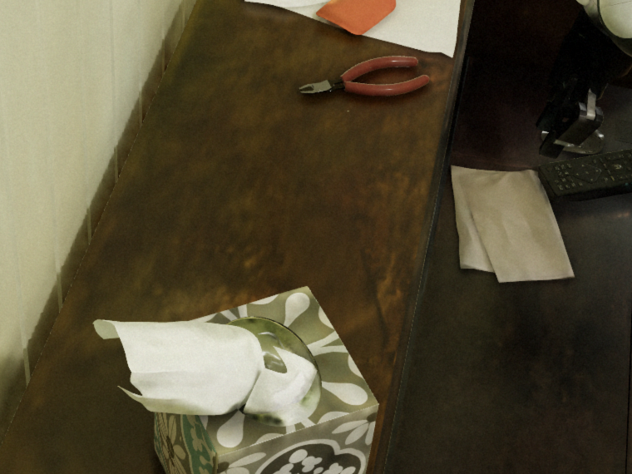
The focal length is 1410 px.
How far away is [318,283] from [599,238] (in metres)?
0.543

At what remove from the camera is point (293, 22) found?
4.588ft

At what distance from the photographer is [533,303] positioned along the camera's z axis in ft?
4.957

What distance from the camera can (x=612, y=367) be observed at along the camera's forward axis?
4.781 ft

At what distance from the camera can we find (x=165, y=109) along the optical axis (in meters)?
1.288

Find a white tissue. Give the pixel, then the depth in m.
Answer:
(221, 360), 0.857 m

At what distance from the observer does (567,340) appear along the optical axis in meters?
1.477

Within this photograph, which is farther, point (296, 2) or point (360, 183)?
point (296, 2)

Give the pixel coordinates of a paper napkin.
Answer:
(491,226)

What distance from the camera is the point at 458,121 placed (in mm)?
1713

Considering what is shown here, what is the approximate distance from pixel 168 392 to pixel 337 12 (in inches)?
25.66

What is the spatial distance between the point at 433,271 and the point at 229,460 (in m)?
0.692

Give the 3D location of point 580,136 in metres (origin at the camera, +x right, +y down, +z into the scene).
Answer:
(0.275, -0.104, 1.472)

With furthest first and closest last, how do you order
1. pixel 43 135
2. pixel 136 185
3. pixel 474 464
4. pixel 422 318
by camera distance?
1. pixel 422 318
2. pixel 474 464
3. pixel 136 185
4. pixel 43 135

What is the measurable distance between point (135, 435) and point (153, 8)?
1.560 ft

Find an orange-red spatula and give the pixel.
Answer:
(369,3)

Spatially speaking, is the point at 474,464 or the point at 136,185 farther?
the point at 474,464

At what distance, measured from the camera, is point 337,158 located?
1262 mm

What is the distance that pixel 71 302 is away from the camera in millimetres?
1114

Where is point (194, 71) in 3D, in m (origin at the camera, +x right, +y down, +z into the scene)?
(-0.115, -0.156, 1.330)
